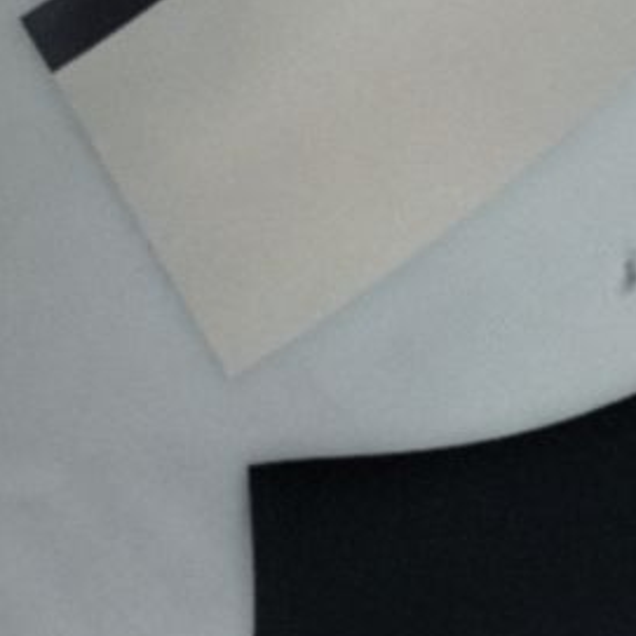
Report the point-to-point distance between the surface at (x=409, y=456) and the surface at (x=585, y=102). Roughly is fine. Write numbers in words.
ten centimetres
What's the camera's distance to the surface at (x=156, y=247)? Roughly is fine. Write numbers in words.
twenty-seven centimetres
How much distance separates the camera from the surface at (x=386, y=461)? Roughly is fine. Write numbers in words.
twenty-eight centimetres
What is the depth value of the surface at (x=409, y=456)? Roughly is fine. Write numbers in words.
twenty-eight centimetres
Give the depth of the surface at (x=442, y=184) relative to the camera. Roughly is fine. Write numbers in words.
twenty-eight centimetres
So how far away from us is the surface at (x=496, y=12) in this picture? Roughly is fine. Write numbers in words.
twenty-eight centimetres
I need to know: is the surface at (x=585, y=102) over 20 centimetres from the camera? Answer yes or no.
yes
Where along the depth axis is the surface at (x=409, y=491), counting from the camera? Roughly is fine. Write numbers in words.
twenty-eight centimetres
